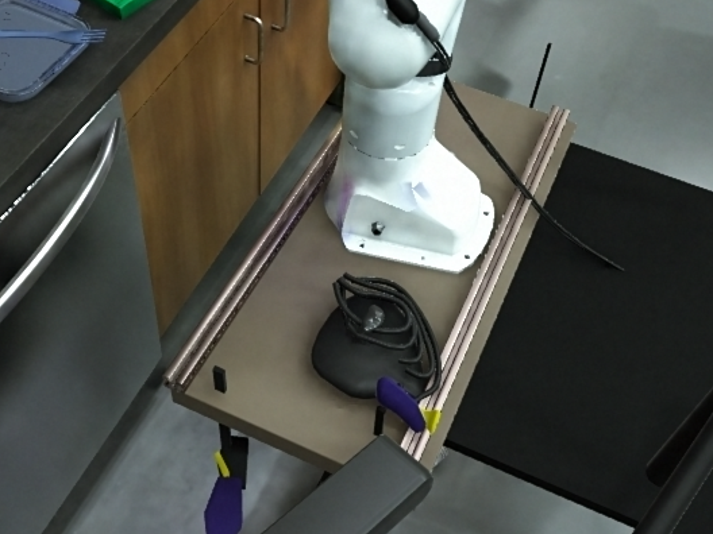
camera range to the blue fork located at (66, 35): 1.19m
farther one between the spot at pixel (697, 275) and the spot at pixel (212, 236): the spot at pixel (212, 236)
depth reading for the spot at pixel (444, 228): 1.09m
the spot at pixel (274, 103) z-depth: 1.91m
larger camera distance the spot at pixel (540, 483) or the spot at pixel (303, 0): the spot at pixel (303, 0)
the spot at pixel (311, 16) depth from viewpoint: 1.93m
